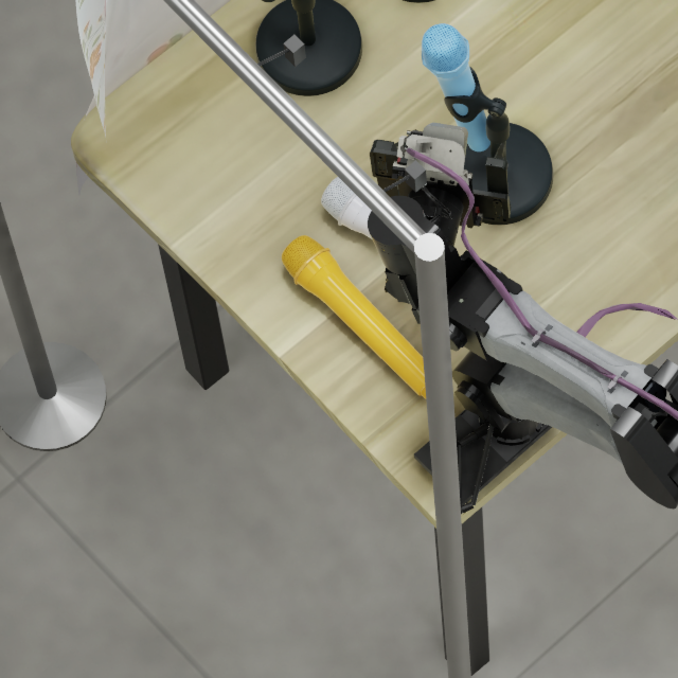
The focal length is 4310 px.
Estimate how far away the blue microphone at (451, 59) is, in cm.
421.8
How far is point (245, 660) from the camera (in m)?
5.157
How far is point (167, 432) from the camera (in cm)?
526.3
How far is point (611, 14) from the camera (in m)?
4.649
